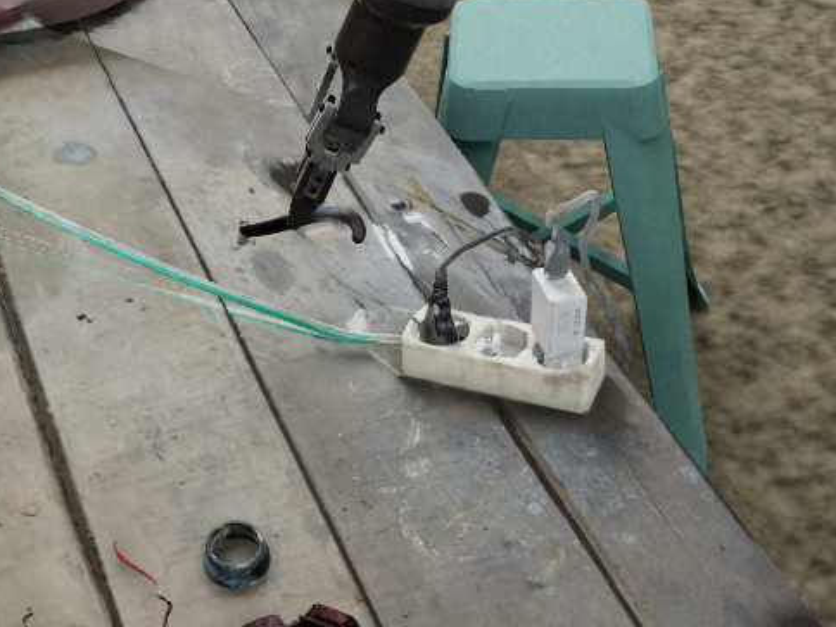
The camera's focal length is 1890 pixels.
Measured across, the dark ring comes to 0.04 m.
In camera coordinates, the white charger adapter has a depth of 1.23 m.
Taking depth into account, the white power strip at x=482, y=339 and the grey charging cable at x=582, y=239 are 0.10 m apart.
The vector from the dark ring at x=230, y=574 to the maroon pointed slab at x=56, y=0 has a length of 0.77 m.
